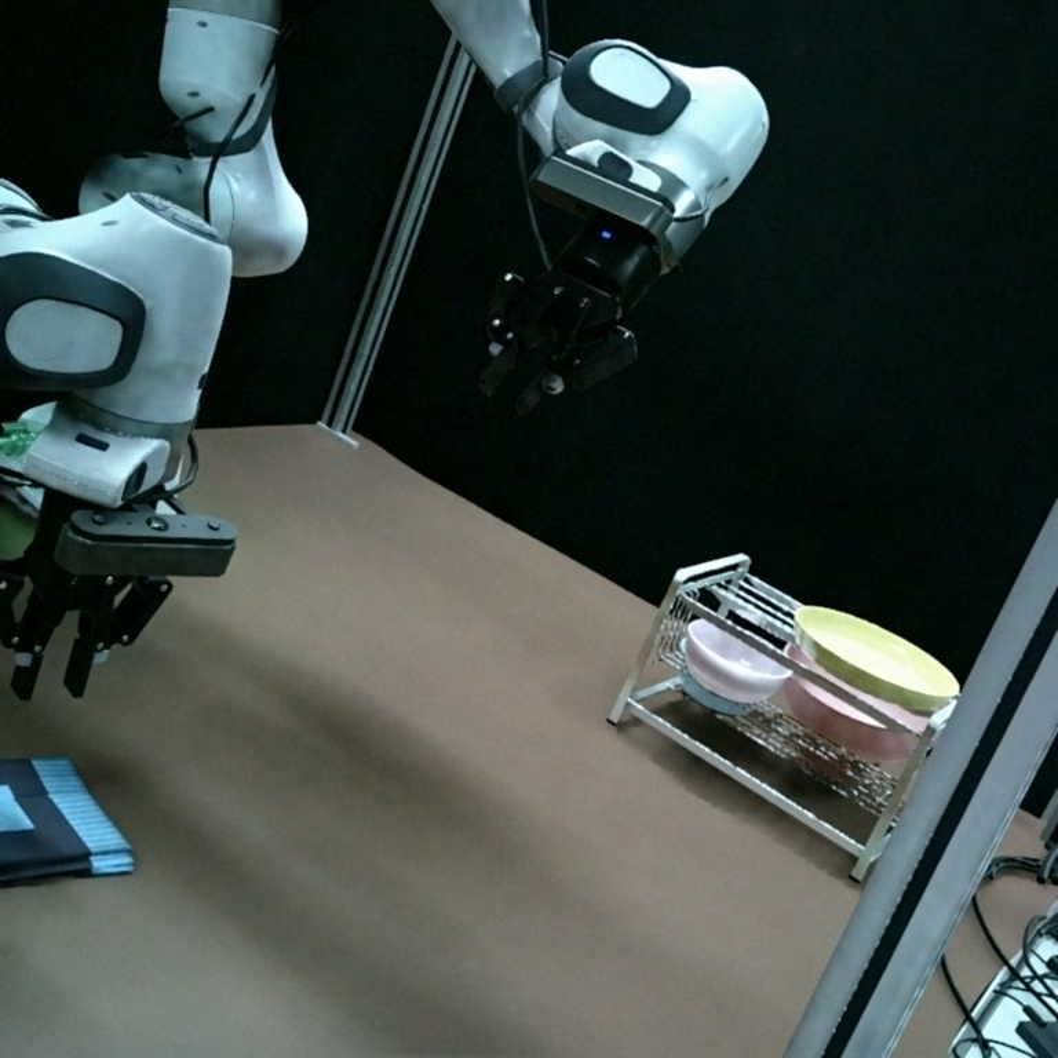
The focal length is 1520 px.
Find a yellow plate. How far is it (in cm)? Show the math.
Position in the image: (856, 661)
Opposite edges: (793, 621), (950, 699)
Apparent span = √((950 - 793)² + (699 - 621)²) = 175 px
True span ≈ 17.3 cm
Distance = focal length · true span / apparent span = 1520 · 17.3 / 175 = 150.3 cm
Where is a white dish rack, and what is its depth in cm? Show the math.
Position in the image: (721, 623)
Opposite edges: (653, 623), (907, 788)
Apparent span = √((907 - 653)² + (788 - 623)²) = 303 px
True span ≈ 31.0 cm
Distance = focal length · true span / apparent span = 1520 · 31.0 / 303 = 155.5 cm
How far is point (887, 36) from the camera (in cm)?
184.3
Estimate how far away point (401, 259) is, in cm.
214.7
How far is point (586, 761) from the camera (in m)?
1.54
